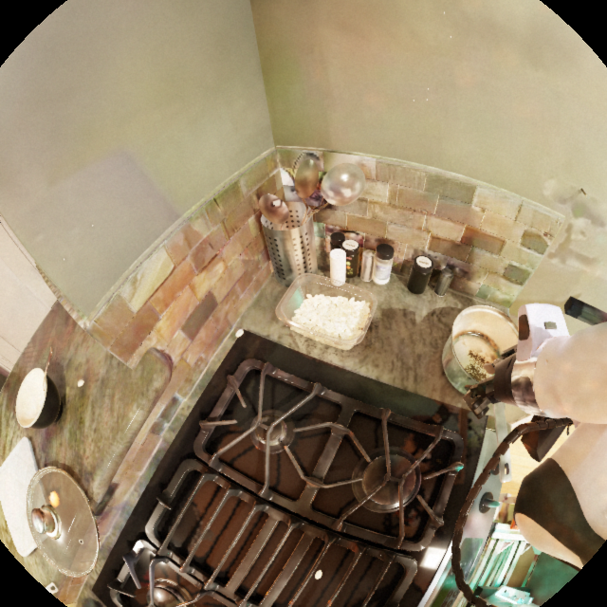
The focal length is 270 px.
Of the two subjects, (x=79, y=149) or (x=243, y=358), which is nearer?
(x=79, y=149)

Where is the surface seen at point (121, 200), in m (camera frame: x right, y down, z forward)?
(-0.239, -0.135, 0.273)

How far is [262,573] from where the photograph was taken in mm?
249

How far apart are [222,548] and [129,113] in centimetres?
68.5

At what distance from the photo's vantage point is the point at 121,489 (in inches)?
13.66

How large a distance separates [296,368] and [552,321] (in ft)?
1.466

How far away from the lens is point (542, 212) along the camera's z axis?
0.341 meters

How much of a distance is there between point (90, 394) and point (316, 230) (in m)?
0.631

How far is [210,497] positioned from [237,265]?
468 millimetres

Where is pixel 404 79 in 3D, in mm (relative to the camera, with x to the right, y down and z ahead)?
(170, -377, 310)

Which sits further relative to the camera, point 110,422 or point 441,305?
point 441,305

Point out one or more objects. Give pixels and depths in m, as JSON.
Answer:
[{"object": "small spice jar", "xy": [383, 266], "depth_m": 0.584}, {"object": "cooking spoon", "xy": [274, 210], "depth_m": 0.480}, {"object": "clear glass lid", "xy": [63, 480], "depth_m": 0.219}]

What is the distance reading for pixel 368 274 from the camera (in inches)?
24.52

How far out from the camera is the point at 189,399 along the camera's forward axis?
0.498m

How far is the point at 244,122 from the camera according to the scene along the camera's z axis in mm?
420

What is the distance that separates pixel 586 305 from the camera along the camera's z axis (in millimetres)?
253

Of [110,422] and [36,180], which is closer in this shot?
[36,180]

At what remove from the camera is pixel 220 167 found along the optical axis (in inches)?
16.43
